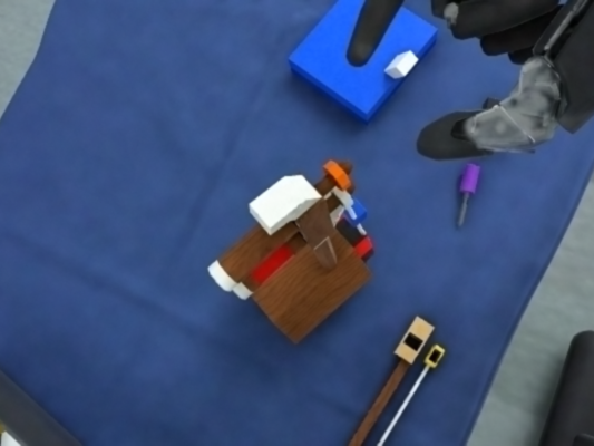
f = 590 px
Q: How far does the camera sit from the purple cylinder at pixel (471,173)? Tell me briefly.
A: 54.5 cm or so.
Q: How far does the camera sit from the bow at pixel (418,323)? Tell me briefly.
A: 51.8 cm or so.
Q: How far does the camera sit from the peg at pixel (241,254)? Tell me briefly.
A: 30.4 cm or so.
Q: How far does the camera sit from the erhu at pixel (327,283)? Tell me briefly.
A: 47.4 cm or so.
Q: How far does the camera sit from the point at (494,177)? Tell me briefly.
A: 55.7 cm or so.
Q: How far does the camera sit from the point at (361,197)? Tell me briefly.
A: 56.9 cm or so.
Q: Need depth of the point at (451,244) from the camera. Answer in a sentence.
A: The point at (451,244) sits about 54.7 cm away.
